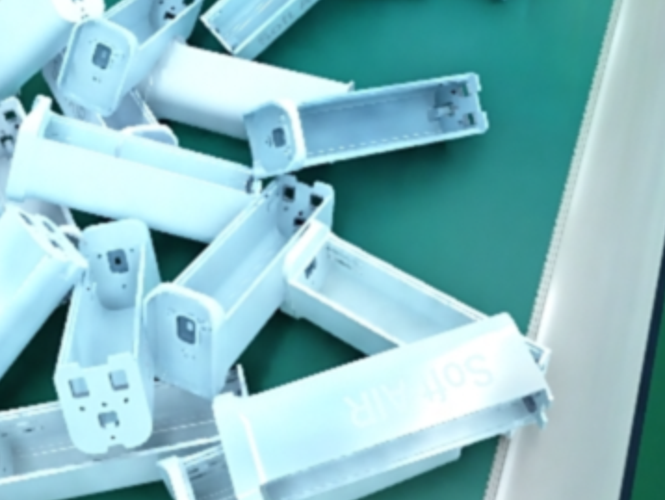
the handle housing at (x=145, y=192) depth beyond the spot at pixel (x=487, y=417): 5 cm
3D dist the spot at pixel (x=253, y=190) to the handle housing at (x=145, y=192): 5 cm
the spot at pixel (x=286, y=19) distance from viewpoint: 45 cm
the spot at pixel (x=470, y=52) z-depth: 46 cm
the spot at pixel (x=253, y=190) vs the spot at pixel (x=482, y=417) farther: the spot at pixel (x=253, y=190)
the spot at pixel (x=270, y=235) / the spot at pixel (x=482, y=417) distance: 13 cm
